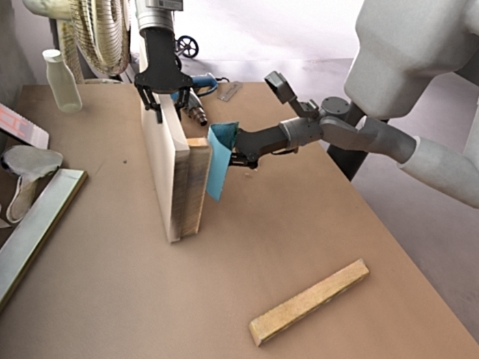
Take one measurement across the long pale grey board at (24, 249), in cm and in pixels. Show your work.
Actual span ≈ 5.5 cm
Opposite edges: (9, 238), (35, 257)
Span in pixels = √((35 - 9)² + (257 - 238)²) = 32 px
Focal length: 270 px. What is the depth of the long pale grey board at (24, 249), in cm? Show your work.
Distance from the camera = focal length · actual span / span in pixels = 270 · 5.5 / 32 = 46.4 cm
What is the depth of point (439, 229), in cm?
182.7
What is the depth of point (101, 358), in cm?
38.5
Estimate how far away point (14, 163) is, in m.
0.514
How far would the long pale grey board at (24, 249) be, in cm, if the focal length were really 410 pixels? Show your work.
Distance from the camera = focal length · actual span / span in pixels = 410 · 5.5 / 32 = 70.5 cm
